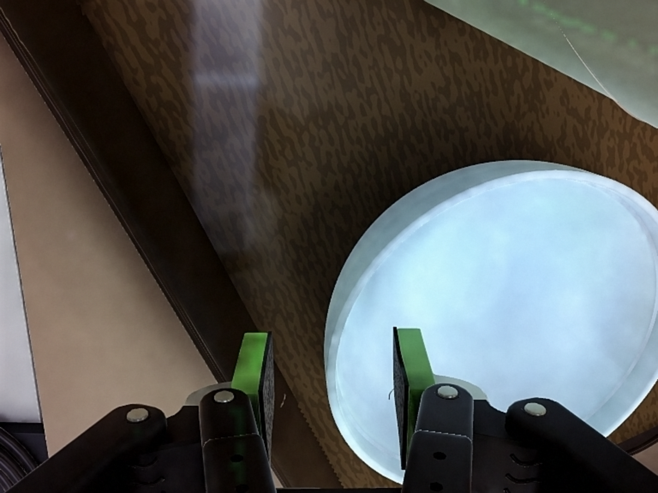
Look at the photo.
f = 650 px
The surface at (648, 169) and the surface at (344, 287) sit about 13.7 centimeters from each other.
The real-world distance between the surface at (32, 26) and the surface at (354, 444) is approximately 14.5 centimeters.
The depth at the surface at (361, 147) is 21.6 centimeters.
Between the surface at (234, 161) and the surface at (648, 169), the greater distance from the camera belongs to the surface at (648, 169).
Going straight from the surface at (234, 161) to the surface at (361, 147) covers 4.2 centimeters.
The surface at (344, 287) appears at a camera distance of 18.1 centimeters.
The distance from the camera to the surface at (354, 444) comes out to 19.8 centimeters.
